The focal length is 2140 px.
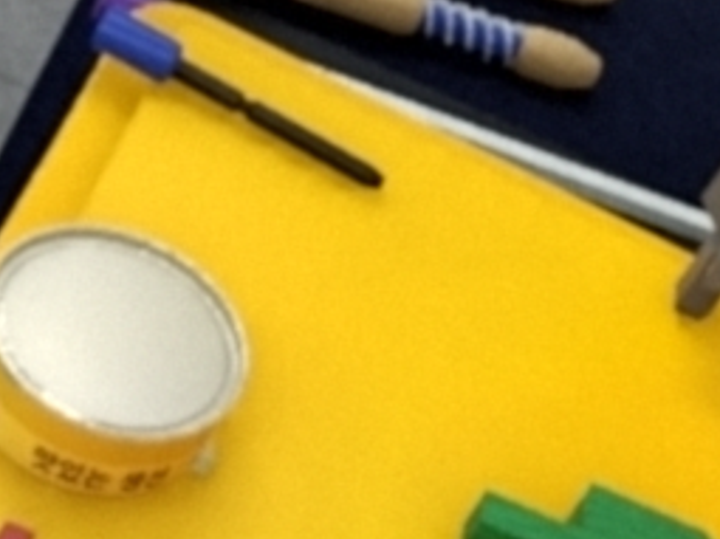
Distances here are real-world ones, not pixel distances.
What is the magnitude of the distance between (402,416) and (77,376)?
0.387 feet

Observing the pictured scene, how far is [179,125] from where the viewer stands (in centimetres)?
68.8

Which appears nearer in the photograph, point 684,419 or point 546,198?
point 684,419

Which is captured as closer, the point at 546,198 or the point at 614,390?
the point at 614,390

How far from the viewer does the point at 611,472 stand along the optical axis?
25.88 inches

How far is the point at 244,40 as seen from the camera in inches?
29.31

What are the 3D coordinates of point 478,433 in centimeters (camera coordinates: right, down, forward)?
(3.5, 4.9, 64.6)

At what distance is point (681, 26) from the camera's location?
1079 mm

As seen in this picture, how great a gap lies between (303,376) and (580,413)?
94 mm

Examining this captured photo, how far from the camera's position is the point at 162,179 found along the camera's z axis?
2.190ft

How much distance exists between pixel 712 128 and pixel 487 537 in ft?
1.546

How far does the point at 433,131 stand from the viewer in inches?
29.56

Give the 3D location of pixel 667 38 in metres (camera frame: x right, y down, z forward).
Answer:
(0.152, -0.115, 1.067)

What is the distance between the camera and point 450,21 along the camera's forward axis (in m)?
0.965

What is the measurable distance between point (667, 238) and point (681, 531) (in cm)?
33.7

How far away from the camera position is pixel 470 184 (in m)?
0.727
